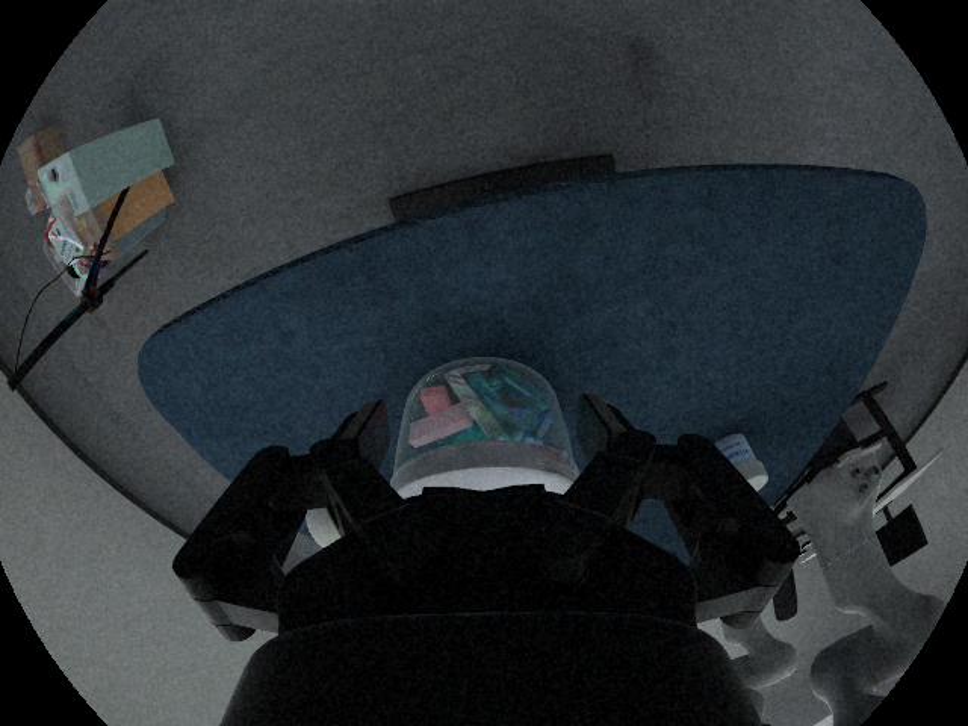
Gripper aimed at the clear jar at pixel (521, 410), within 0.79 cm? (Y/N)
Answer:
N.
What direction, left or right, puts the gripper in line with point (266, 297)?
Answer:
Point (266, 297)? left.
How far does point (837, 257) sit to either side of the jaws, in centimetres? No need to be exact.
Answer:
From here, 23 cm to the right.
